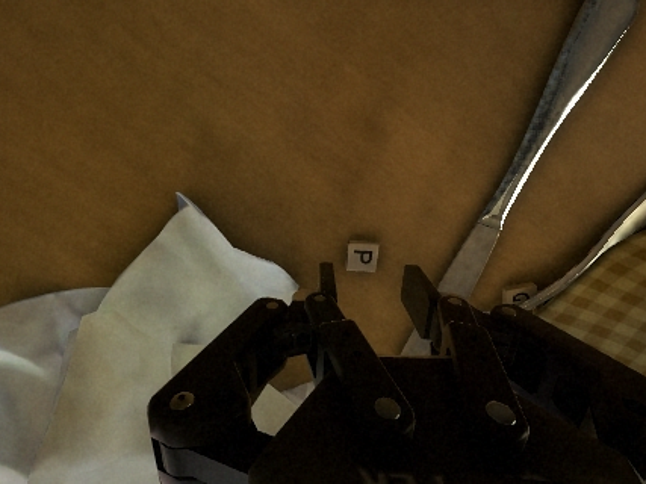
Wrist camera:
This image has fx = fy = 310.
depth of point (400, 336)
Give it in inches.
It's about 8.5 inches away.
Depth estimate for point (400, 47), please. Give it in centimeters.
I'd say 15.6 centimeters.
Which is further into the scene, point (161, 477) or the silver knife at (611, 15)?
The silver knife at (611, 15), by depth.
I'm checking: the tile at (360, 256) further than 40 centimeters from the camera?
Nope
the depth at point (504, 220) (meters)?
It's 0.189 meters away.
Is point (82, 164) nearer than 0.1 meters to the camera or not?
Nope
